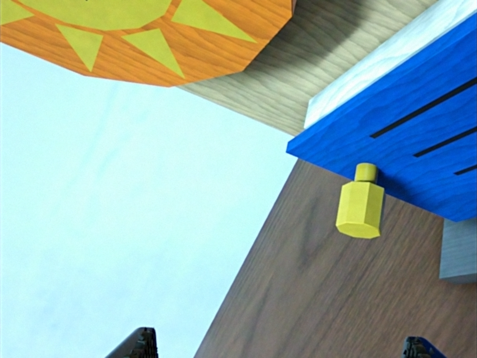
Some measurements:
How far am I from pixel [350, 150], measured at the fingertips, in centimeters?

That's about 11.3 centimeters.

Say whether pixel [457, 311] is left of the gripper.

No

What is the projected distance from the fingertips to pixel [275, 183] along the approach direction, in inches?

13.3 inches along the approach axis.

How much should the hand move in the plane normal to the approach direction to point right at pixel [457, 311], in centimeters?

To line the gripper up with pixel [457, 311] in its own frame, it should move 8.0 centimeters to the right and 8.6 centimeters down.

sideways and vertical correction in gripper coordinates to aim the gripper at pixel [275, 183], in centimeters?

It's 0.3 centimeters to the right and 14.3 centimeters down.

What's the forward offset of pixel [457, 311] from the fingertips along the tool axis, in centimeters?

I'd say 11.8 centimeters.

